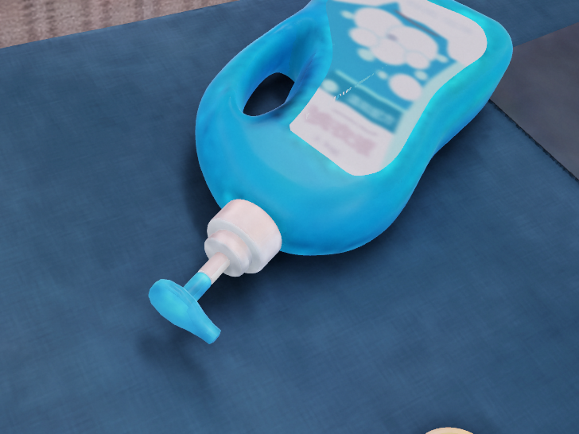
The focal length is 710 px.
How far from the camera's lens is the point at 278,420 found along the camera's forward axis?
0.330 metres

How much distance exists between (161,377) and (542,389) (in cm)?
19.2

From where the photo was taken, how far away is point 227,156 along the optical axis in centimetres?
36.0

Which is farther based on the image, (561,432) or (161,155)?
(161,155)

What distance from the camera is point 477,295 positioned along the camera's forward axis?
393mm

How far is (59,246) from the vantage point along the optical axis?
1.203ft

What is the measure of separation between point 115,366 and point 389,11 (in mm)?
269

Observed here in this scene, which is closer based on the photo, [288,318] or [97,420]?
[97,420]

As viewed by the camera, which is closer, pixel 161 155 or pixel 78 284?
pixel 78 284

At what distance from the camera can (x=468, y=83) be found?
416 millimetres

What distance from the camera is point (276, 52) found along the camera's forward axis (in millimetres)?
431

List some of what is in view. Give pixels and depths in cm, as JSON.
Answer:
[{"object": "blue pump bottle", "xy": [386, 43], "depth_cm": 41.9}]

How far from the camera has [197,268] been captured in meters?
0.373

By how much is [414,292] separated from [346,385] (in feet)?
0.232

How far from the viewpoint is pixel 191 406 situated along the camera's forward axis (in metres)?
0.327

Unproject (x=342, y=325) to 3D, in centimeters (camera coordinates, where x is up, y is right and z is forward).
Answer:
(-5.6, 2.7, 36.7)

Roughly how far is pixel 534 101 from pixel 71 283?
339mm

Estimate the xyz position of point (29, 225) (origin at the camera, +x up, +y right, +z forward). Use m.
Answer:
(-0.004, -0.137, 0.371)
